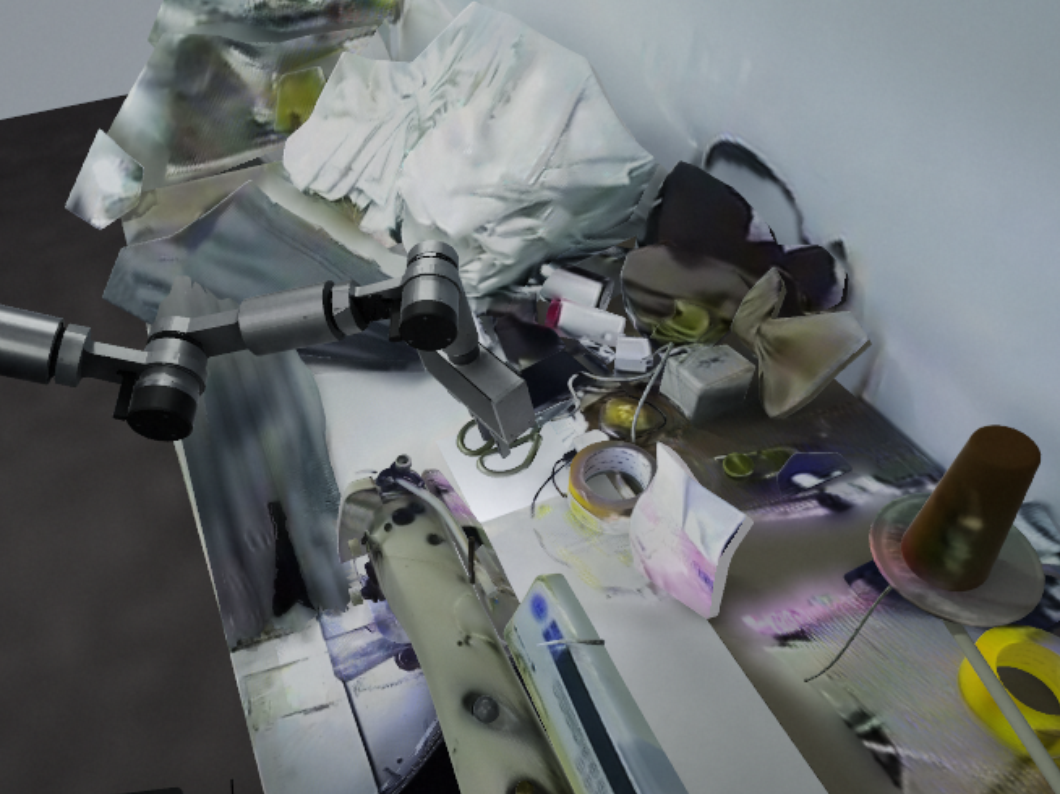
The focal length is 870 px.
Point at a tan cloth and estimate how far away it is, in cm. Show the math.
Pixel: (786, 342)
Edge pixels: (745, 295), (828, 383)
Size in the image = sqrt((828 - 745)^2 + (383 - 295)^2) = 121 px
Real size: about 15.6 cm
Depth = focal length * real size / size in the image = 870 * 15.6 / 121 = 112.2 cm
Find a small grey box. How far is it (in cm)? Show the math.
Pixel: (692, 394)
Edge pixels: (660, 395), (753, 372)
Size in the image = sqrt((753 - 660)^2 + (395 - 372)^2) = 96 px
Real size: about 12.7 cm
Depth = focal length * real size / size in the image = 870 * 12.7 / 96 = 115.1 cm
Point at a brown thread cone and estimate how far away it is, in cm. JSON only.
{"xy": [958, 504], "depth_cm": 57.4}
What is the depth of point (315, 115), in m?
1.75
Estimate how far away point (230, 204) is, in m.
1.54
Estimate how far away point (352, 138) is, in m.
1.60
